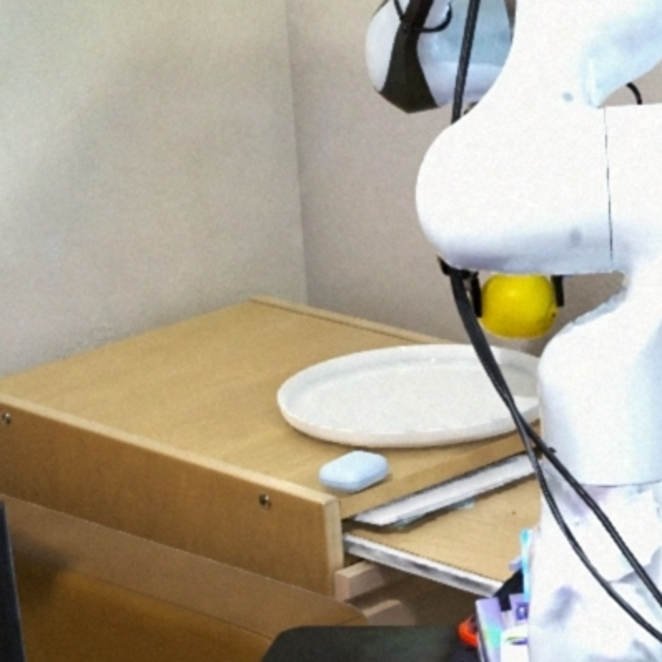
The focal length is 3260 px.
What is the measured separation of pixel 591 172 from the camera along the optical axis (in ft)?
6.996

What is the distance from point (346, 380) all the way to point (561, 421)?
0.937 m

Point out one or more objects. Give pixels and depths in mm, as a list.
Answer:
- white plate [411, 386]: 3090 mm

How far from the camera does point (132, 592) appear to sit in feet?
9.022

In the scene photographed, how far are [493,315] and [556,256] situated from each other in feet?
2.499

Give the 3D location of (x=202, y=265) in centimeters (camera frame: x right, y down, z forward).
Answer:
(-13.6, -6.9, 345.0)

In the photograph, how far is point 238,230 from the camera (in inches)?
136.86

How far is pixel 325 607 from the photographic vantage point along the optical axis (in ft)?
8.748

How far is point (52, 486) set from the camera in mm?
3123

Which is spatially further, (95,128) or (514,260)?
(95,128)

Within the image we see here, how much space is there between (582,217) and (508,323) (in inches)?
30.84

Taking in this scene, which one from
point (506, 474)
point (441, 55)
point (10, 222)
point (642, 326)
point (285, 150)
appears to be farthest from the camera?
point (285, 150)

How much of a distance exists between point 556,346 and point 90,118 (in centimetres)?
120.4

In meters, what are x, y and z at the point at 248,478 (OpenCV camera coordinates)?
(-0.073, 0.130, 2.888)

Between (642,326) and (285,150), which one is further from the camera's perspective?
(285,150)

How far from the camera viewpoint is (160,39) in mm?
3364

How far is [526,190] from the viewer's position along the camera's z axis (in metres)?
2.136

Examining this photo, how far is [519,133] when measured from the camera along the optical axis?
214.7 centimetres
